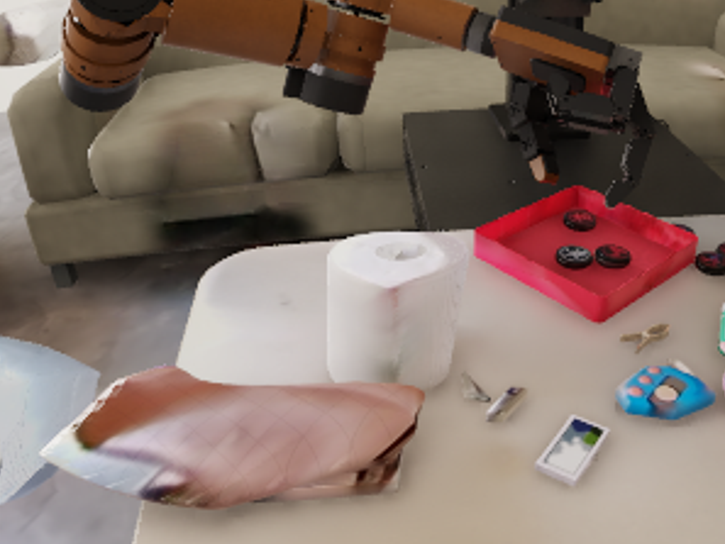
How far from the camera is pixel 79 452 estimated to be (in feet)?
1.77

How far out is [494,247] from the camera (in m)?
0.79

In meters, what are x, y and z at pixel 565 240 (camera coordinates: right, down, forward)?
(0.249, -0.040, 0.841)

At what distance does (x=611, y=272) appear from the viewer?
773 mm

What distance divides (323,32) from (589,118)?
0.944 feet

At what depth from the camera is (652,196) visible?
1066 millimetres

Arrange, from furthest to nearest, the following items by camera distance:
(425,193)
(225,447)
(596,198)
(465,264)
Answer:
(425,193), (596,198), (465,264), (225,447)

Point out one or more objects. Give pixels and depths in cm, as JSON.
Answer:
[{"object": "white paper roll", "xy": [401, 313], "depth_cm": 57.0}, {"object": "small printed box", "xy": [572, 440], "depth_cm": 54.8}, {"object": "red plastic tray", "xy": [535, 232], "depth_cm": 86.2}, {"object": "pinkish-brown pouch", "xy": [335, 428], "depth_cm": 51.6}, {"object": "blue gadget", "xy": [670, 386], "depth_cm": 57.8}]

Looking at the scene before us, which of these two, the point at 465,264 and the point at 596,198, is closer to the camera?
the point at 465,264

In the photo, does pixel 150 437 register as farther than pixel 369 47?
No

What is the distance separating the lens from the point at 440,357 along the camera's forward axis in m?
0.61

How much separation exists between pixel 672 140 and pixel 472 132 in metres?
0.40

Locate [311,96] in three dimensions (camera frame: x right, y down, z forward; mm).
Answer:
(-58, -192, 756)

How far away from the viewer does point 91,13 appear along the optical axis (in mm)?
627

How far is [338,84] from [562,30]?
247 millimetres

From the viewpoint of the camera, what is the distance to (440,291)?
571 millimetres

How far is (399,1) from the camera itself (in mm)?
708

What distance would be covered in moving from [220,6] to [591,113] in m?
0.38
